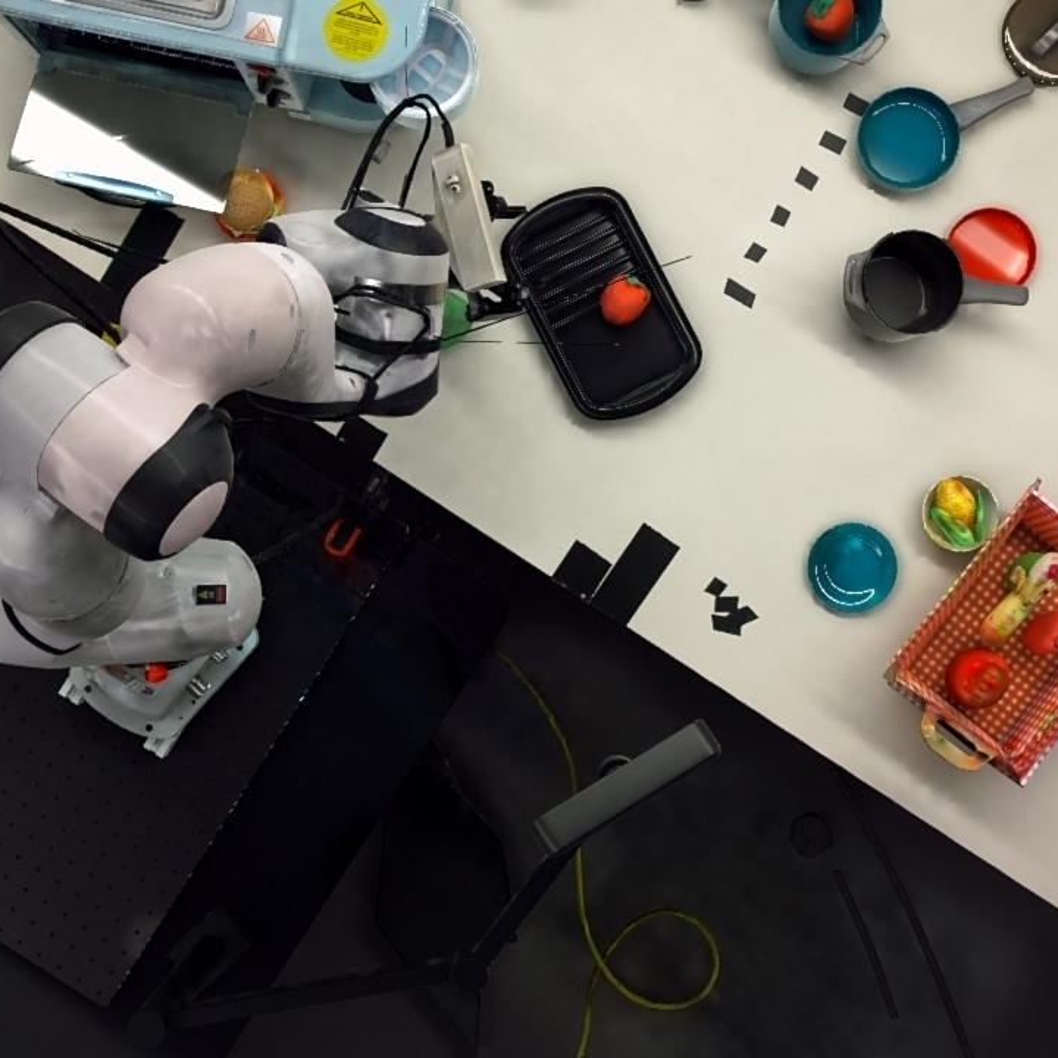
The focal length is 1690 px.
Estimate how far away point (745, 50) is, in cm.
189.9
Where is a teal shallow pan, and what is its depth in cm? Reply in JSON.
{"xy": [902, 137], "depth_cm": 188.7}
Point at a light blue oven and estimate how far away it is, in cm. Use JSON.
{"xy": [143, 115], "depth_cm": 186.8}
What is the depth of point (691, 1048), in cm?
263.0
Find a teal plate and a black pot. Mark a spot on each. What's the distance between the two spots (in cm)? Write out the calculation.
Teal plate: pixel (847, 584), depth ~ 187.6 cm
Black pot: pixel (913, 293), depth ~ 188.1 cm
Offset across the image ~ 33.2 cm
Depth offset = 188.1 - 187.6 = 0.5 cm
Distance = sqrt(offset across the image**2 + depth offset**2) = sqrt(33.2**2 + 0.5**2) = 33.2 cm
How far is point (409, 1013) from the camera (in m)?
2.65
